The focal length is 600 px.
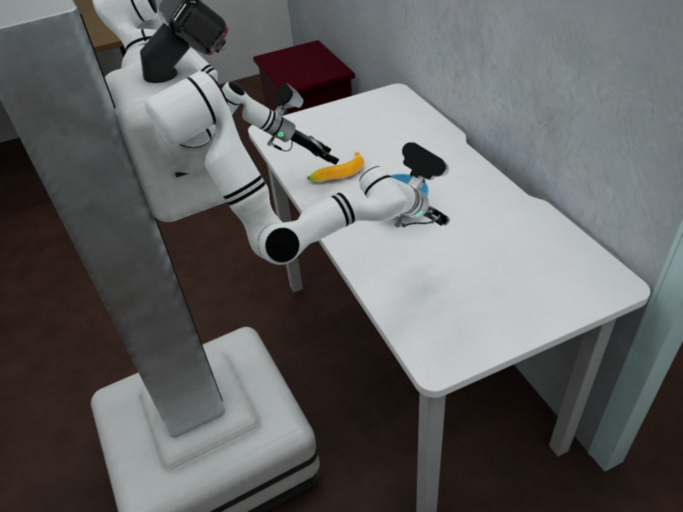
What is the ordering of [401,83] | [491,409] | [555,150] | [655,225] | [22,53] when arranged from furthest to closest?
[401,83] > [491,409] > [555,150] > [655,225] > [22,53]

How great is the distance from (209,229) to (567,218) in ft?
5.716

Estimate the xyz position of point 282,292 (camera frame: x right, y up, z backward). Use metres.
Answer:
(-0.245, -0.151, -2.484)

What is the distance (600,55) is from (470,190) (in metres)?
0.498

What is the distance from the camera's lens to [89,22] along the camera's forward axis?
2.893m

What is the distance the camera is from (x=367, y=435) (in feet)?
6.477

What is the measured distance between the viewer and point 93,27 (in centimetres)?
284.4

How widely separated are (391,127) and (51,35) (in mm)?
1201

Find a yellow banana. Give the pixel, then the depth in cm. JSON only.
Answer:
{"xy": [339, 172], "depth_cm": 172.9}

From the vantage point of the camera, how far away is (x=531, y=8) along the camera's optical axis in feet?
4.729

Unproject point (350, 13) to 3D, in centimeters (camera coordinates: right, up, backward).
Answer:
(3.6, 98.3, -242.7)

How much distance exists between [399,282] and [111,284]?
0.644 meters

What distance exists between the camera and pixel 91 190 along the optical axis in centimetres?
109.7

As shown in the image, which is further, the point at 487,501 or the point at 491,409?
the point at 491,409

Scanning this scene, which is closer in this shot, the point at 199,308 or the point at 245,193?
the point at 245,193

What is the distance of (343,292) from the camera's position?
8.068 feet

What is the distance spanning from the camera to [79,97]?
3.256 ft

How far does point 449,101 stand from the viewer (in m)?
1.940
